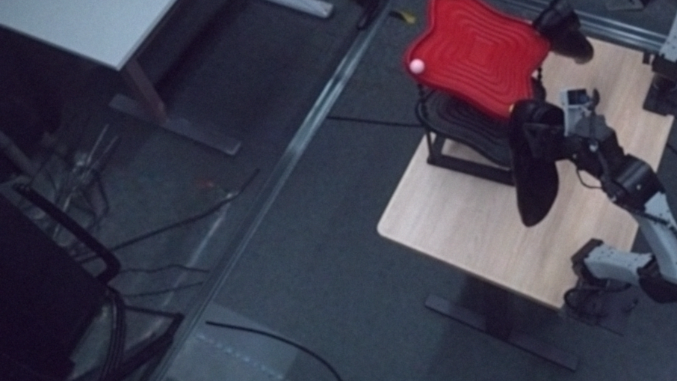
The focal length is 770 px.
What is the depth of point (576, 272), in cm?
174.0
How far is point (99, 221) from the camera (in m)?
2.894
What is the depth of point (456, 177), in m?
2.041
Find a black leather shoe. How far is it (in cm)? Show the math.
Position in the image: (569, 40)
Endpoints: (550, 44), (581, 23)
Apparent span = sqrt((581 - 550)^2 + (44 - 23)^2) = 37 px
Physical span ≈ 9.0 cm
Distance = focal length * physical span / apparent span = 770 * 9.0 / 37 = 187.3 cm
